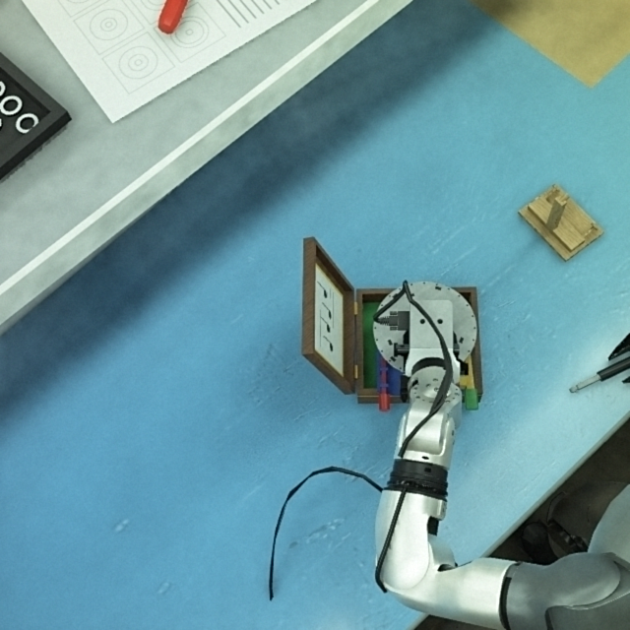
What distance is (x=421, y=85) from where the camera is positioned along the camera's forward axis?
1.447 metres

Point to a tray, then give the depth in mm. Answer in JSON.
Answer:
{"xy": [33, 140], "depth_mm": 865}

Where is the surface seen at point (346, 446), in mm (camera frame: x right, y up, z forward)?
(42, -173, 1239)

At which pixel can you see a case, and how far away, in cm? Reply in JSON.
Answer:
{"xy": [328, 282], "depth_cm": 120.2}

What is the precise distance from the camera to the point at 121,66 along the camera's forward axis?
91.4 centimetres

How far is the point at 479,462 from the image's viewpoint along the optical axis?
48.03 inches

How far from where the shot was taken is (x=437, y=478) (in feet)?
3.189

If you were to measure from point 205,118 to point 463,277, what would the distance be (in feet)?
1.803

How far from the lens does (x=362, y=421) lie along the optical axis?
1.251 m

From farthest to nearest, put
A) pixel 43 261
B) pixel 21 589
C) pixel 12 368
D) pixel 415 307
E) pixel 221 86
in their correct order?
1. pixel 12 368
2. pixel 21 589
3. pixel 415 307
4. pixel 221 86
5. pixel 43 261

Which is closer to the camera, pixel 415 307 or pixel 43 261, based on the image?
pixel 43 261

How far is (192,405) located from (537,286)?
504 mm

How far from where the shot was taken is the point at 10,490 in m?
1.246

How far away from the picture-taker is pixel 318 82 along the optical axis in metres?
1.462

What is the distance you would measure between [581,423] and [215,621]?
533 mm

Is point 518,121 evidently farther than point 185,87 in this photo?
Yes

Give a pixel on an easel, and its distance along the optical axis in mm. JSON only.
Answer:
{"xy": [549, 210], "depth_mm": 1331}

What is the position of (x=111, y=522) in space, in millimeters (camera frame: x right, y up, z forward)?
(-264, -269, 1221)

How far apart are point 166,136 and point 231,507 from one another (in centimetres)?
53.6

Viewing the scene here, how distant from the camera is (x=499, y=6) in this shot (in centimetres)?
149.4
